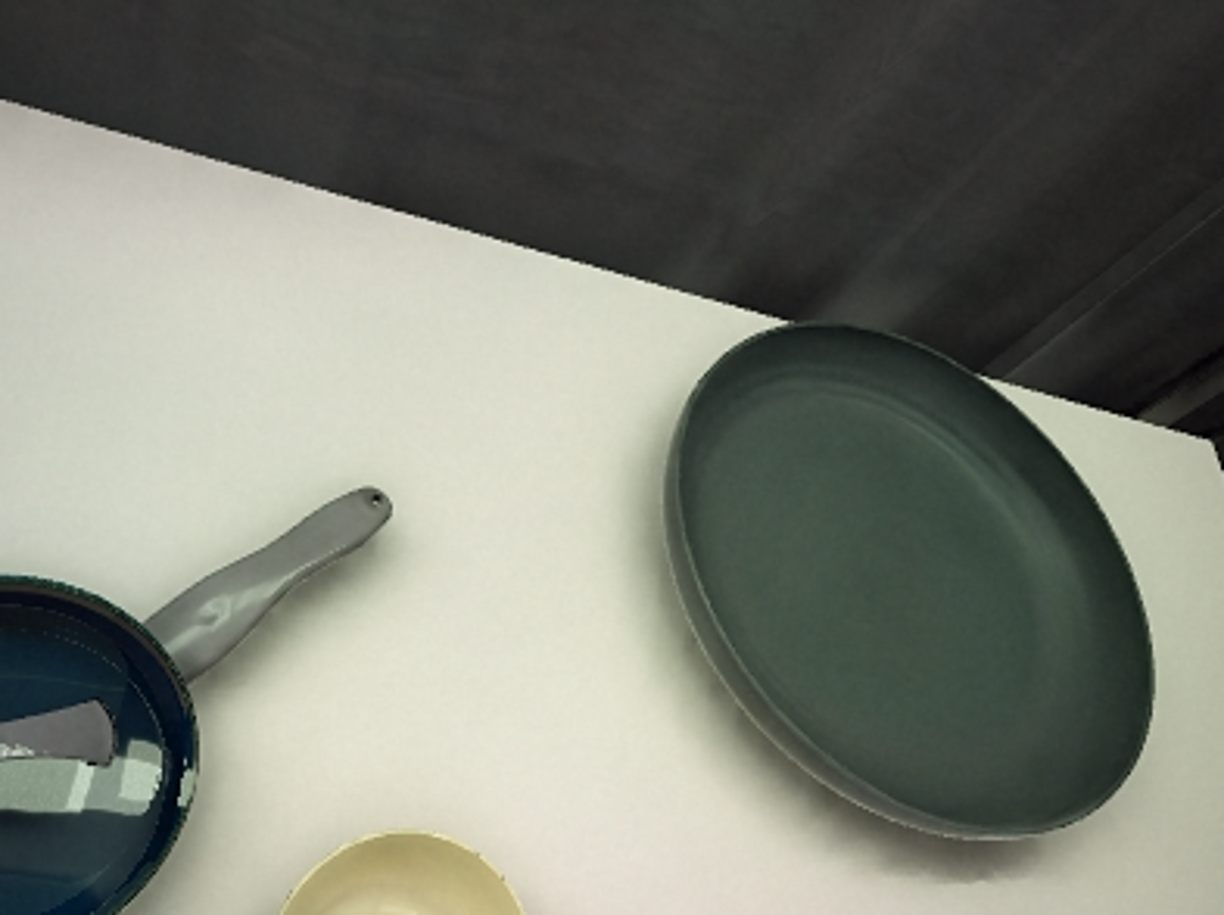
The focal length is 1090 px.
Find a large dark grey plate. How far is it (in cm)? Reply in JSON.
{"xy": [839, 468], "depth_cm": 53.1}
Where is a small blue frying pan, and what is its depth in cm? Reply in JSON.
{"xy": [244, 595], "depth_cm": 36.0}
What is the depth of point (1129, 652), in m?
0.509
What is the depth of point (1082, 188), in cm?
117.0
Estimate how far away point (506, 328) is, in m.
0.498
